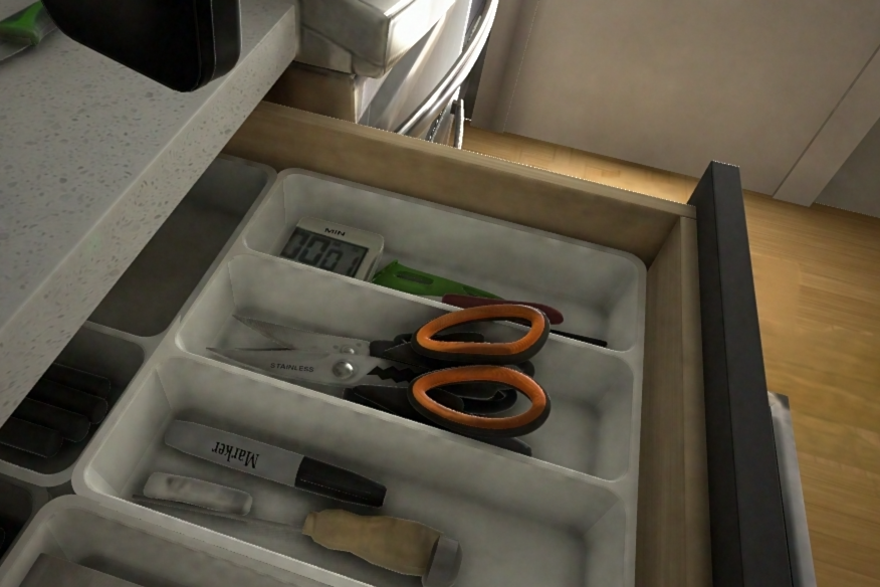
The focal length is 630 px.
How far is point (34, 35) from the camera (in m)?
0.354
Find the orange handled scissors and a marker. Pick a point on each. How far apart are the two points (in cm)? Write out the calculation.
Orange handled scissors: at (388, 387), depth ≈ 37.2 cm
Marker: at (315, 470), depth ≈ 35.9 cm
Difference in the image plane ≈ 6.2 cm
Depth difference = 37.2 - 35.9 = 1.3 cm
Distance = √(difference in the image plane² + depth difference²) = √(6.2² + 1.3²) = 6.3 cm
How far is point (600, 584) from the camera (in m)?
0.328
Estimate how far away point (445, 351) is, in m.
0.376
